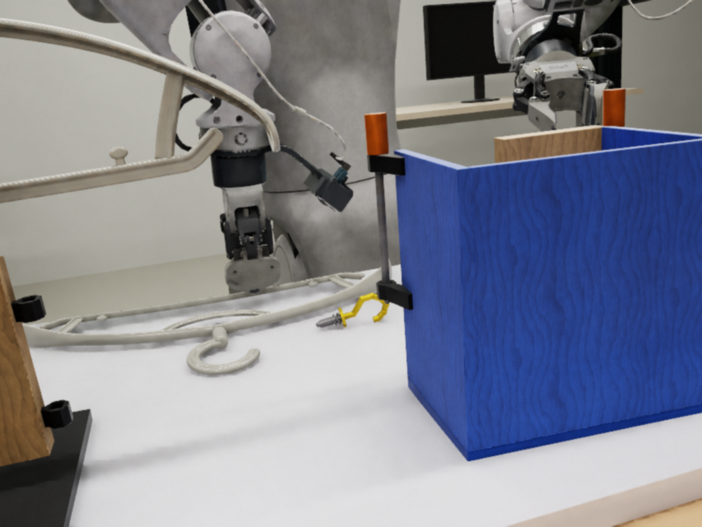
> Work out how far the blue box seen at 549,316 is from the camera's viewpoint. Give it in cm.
40.0 centimetres
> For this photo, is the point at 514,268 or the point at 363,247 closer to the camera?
the point at 514,268
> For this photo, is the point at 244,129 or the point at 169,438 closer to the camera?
the point at 169,438
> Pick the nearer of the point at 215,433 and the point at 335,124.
the point at 215,433
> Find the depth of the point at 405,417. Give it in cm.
47.3 centimetres
